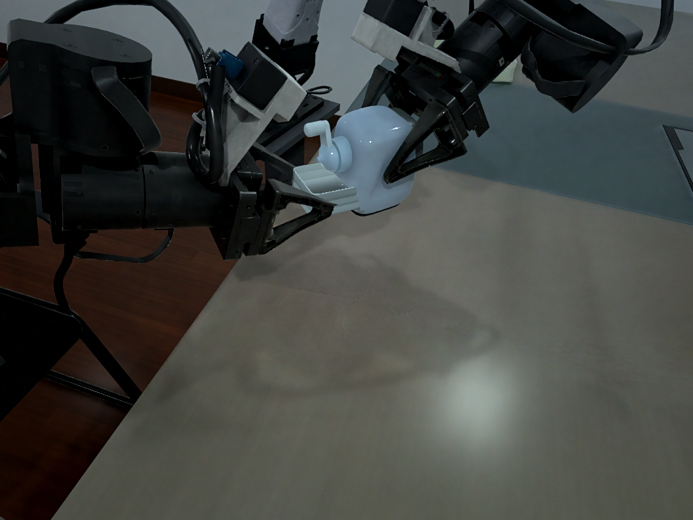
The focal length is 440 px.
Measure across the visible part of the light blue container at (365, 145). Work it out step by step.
Real size ≈ 9.8 cm
Edge pixels: (355, 110), (383, 210)
Apparent size = √((383 - 355)² + (210 - 110)²) = 104 px
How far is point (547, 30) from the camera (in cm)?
31.8
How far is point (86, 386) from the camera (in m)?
1.13
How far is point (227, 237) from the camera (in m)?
0.33
